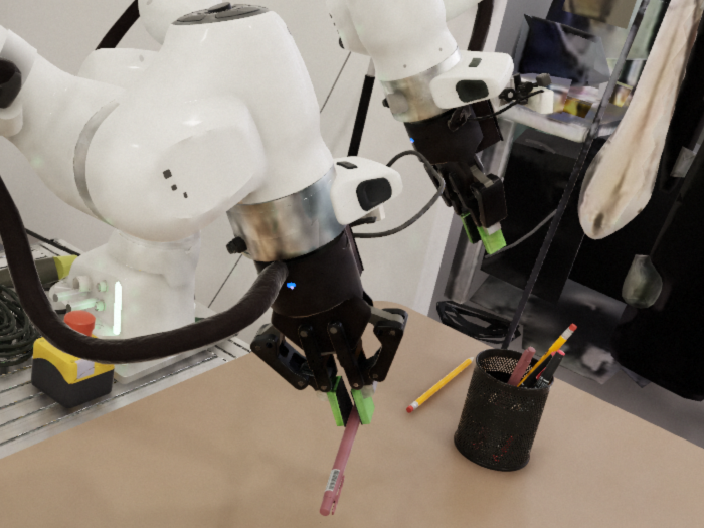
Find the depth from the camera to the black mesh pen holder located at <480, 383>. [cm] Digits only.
96.0

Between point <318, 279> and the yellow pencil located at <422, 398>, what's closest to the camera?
point <318, 279>

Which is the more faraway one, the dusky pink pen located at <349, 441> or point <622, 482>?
point <622, 482>

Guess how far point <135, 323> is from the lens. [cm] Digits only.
127.2

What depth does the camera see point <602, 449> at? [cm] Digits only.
105.6

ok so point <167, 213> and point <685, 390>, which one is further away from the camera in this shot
point <685, 390>

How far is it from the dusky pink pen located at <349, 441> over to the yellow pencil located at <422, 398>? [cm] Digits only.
31.4

